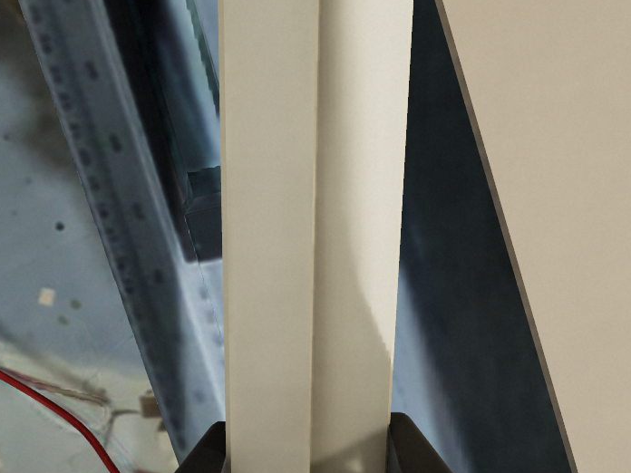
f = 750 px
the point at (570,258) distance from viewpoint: 0.146 m
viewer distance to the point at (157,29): 0.244 m
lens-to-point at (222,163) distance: 0.086 m
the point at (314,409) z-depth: 0.103 m
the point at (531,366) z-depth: 0.265 m
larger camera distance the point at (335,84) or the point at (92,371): the point at (92,371)
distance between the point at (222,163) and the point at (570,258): 0.085 m
